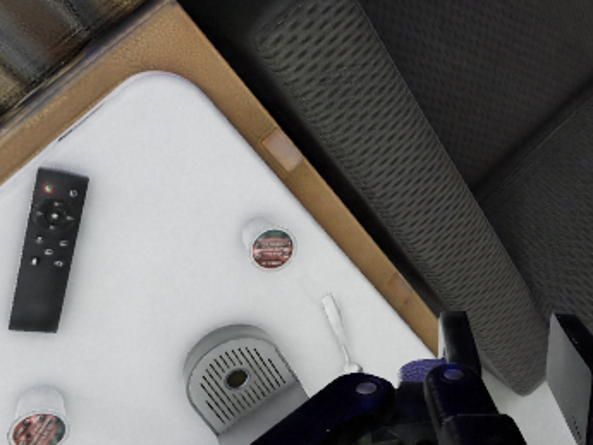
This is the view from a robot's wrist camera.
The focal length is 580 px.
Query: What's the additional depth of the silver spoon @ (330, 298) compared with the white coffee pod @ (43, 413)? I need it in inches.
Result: 4.6 inches
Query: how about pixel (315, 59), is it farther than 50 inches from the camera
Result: no
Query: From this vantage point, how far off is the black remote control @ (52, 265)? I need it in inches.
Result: 21.7 inches
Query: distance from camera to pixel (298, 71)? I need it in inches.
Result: 25.2 inches
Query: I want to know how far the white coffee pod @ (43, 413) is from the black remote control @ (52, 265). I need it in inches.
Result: 5.4 inches
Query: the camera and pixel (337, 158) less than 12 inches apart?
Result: no
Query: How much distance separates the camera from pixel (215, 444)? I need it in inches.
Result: 27.5 inches
